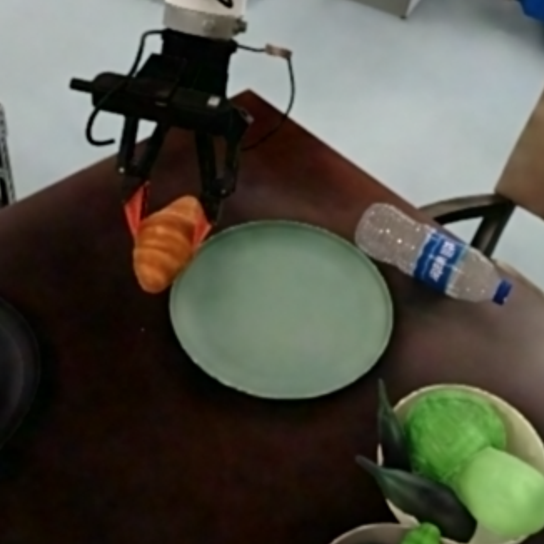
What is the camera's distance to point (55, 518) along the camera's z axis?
0.849 metres

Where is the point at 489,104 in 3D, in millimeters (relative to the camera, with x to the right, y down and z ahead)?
(701, -538, 2635)

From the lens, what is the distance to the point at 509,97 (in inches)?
105.16

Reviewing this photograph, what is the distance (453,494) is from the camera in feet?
2.641

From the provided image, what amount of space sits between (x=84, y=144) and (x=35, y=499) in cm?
160.1

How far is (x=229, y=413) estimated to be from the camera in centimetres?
93.7

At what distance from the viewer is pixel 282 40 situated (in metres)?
2.764

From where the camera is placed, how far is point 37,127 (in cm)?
235.5

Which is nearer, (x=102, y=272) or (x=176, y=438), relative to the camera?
(x=176, y=438)

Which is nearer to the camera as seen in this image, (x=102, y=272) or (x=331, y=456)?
(x=331, y=456)

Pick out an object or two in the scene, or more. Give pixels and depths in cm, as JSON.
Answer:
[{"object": "toy eggplant", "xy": [411, 488], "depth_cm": 79.8}, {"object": "croissant", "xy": [156, 252], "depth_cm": 94.6}, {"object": "light green toy vegetable", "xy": [528, 508], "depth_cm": 76.1}, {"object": "empty green plate", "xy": [271, 277], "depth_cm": 105.7}]

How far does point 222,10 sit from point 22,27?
2039mm

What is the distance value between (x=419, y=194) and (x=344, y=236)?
124.7 cm

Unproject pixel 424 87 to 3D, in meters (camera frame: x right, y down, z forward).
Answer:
(0.495, -0.597, 2.662)

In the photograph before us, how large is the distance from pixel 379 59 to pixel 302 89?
33.6cm

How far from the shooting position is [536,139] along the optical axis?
4.532ft

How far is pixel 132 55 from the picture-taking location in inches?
103.30
